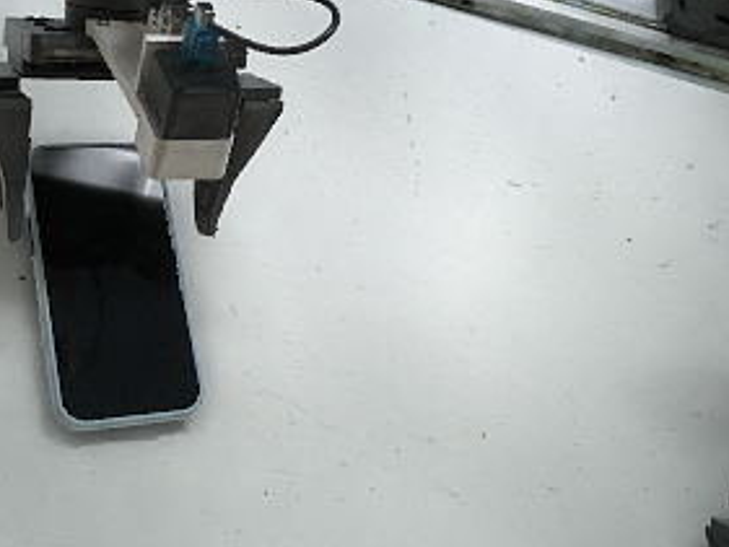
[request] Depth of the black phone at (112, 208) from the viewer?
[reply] Roughly 62.7 centimetres from the viewpoint.
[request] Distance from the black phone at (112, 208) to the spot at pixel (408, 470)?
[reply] It comes to 20.5 centimetres.
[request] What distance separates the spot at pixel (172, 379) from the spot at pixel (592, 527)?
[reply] It comes to 24.7 centimetres.
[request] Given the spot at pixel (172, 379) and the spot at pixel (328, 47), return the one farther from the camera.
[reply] The spot at pixel (328, 47) sits farther back.
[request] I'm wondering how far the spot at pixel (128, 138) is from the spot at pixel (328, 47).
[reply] Around 14.8 centimetres, point to point.
